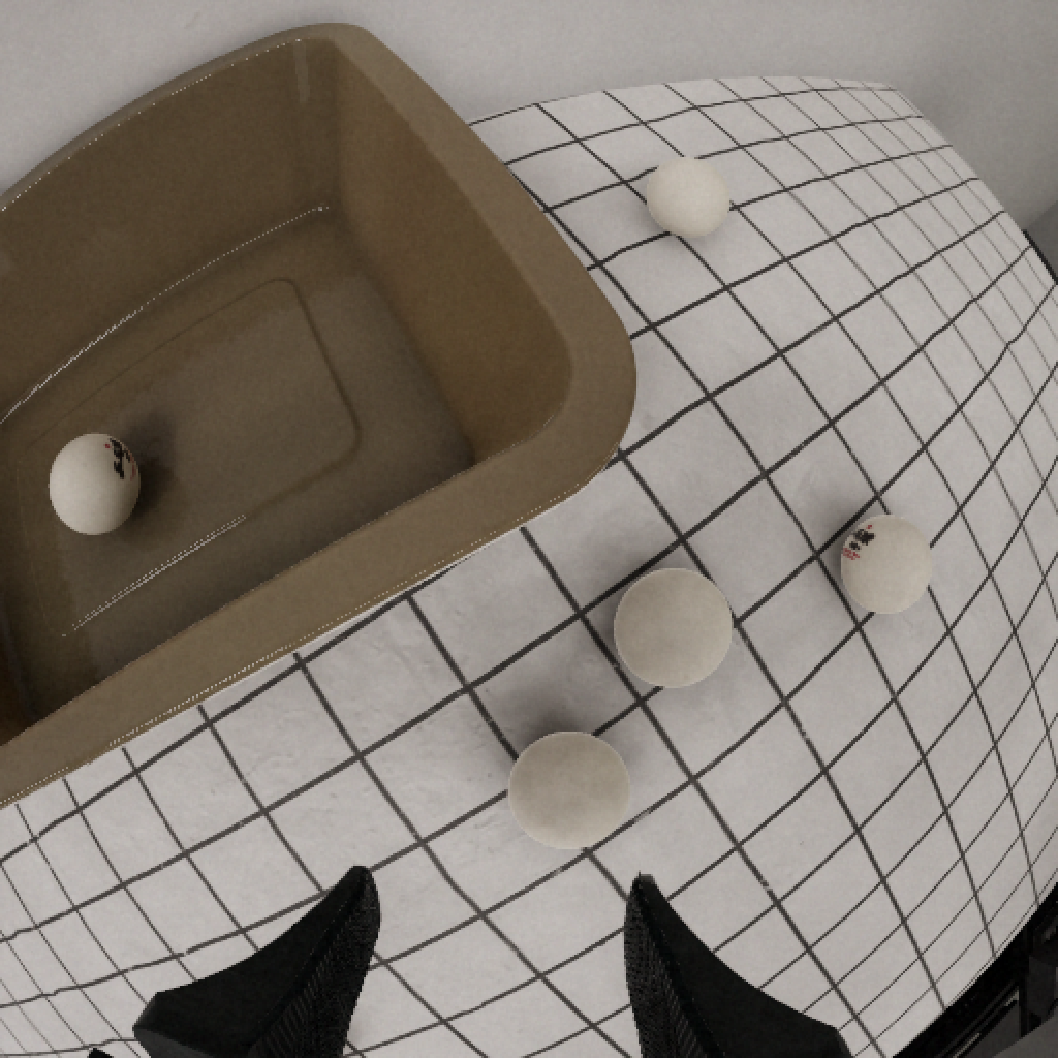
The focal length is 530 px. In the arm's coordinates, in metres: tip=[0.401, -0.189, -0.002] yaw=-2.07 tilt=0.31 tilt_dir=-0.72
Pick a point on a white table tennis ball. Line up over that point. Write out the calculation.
White table tennis ball: at (899, 554)
Spot straight below the gripper: (496, 822)
Offset right in the image: about 0.145 m
Offset up in the image: about 0.092 m
Image right, in the arm's axes = (cos(yaw), sin(yaw)) = (cos(-2.07), sin(-2.07)) = (-0.479, -0.878)
Image up, in the arm's axes = (-sin(yaw), cos(yaw)) = (0.878, -0.479)
Move = offset right * image right + offset up * image up = 0.145 * (-0.479, -0.878) + 0.092 * (0.878, -0.479) = (0.011, -0.171) m
New position = tip + move = (0.401, -0.189) + (0.011, -0.171) = (0.412, -0.360) m
Length of the move = sqrt(0.011^2 + (-0.171)^2) = 0.171 m
Lined up before moving (within 0.02 m)? 0.171 >= 0.02, so no
